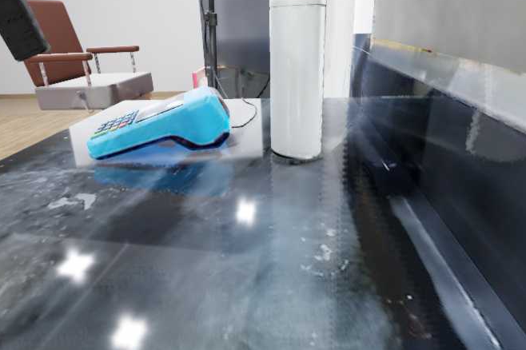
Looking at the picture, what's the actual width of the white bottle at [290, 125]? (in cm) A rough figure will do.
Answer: 5 centimetres
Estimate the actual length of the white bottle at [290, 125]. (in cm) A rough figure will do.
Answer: 15 centimetres
